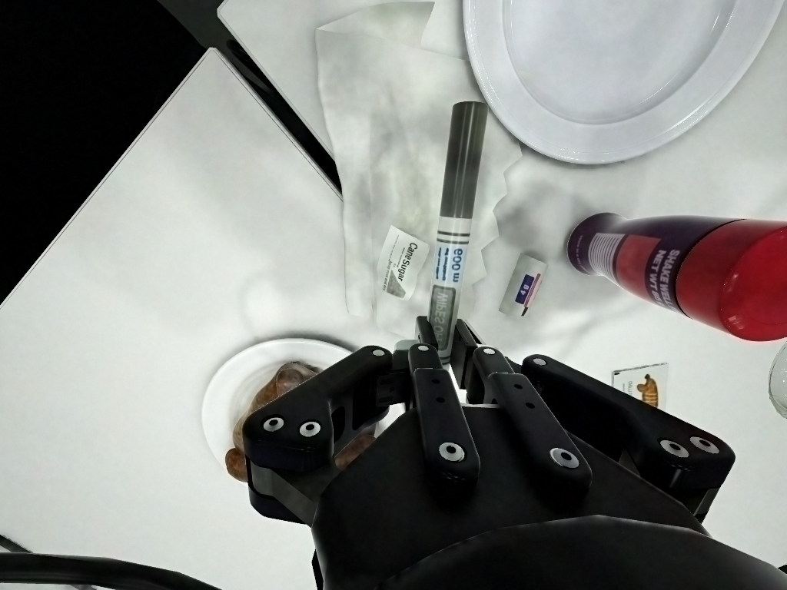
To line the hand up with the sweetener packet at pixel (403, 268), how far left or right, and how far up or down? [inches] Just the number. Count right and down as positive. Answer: [-0.7, -0.8]
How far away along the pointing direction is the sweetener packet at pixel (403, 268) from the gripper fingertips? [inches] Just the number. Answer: 2.9
